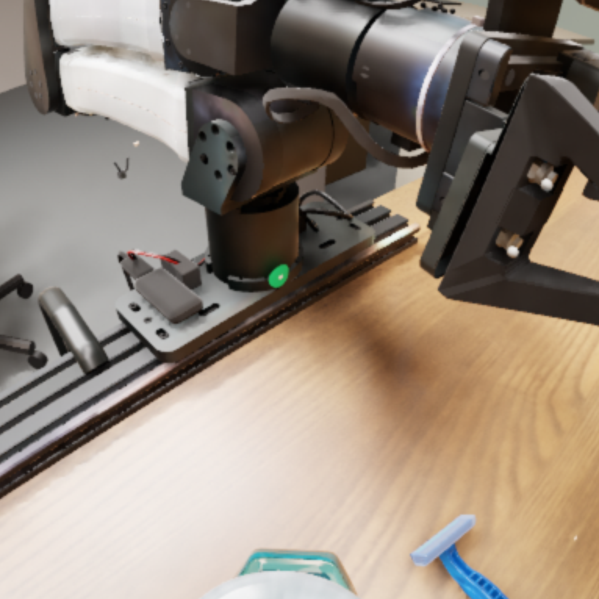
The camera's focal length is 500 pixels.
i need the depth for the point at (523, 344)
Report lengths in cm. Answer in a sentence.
The photo places the point at (523, 344) at a depth of 34.3 centimetres.
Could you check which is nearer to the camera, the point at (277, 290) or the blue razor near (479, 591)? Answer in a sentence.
Of the blue razor near (479, 591) and the point at (277, 290), the one nearer the lens is the blue razor near (479, 591).
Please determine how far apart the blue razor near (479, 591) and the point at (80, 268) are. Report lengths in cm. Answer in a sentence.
The distance of the blue razor near (479, 591) from the point at (80, 268) is about 170.8 centimetres.
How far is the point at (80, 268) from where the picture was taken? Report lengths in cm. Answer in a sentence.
The distance from the camera to the point at (80, 268) is 165.5 centimetres.
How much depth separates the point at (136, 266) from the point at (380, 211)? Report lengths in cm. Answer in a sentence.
Taking the point at (136, 266) as the reference, the point at (380, 211) is farther away by 10.6 centimetres.
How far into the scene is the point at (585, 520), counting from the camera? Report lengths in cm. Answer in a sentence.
Measured from the camera, the point at (585, 520) is 23.4 centimetres away.
